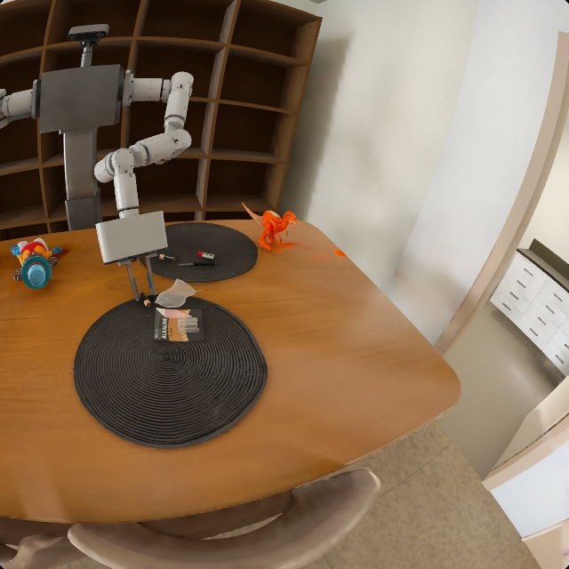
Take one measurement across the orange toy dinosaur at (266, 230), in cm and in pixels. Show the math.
Real span ≈ 12.8 cm
Edges: (263, 247), (270, 210)
Apparent span = sqrt((270 - 263)^2 + (247 - 210)^2) = 38 px
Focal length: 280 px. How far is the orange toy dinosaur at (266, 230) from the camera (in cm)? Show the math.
Distance = focal length * real span / apparent span = 280 * 12.8 / 38 = 94.3 cm
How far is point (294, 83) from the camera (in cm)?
170.6
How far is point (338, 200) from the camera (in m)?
2.07
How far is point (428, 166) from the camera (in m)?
1.30
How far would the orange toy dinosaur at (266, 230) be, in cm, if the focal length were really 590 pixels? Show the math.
Distance = focal length * real span / apparent span = 590 * 12.8 / 38 = 198.7 cm
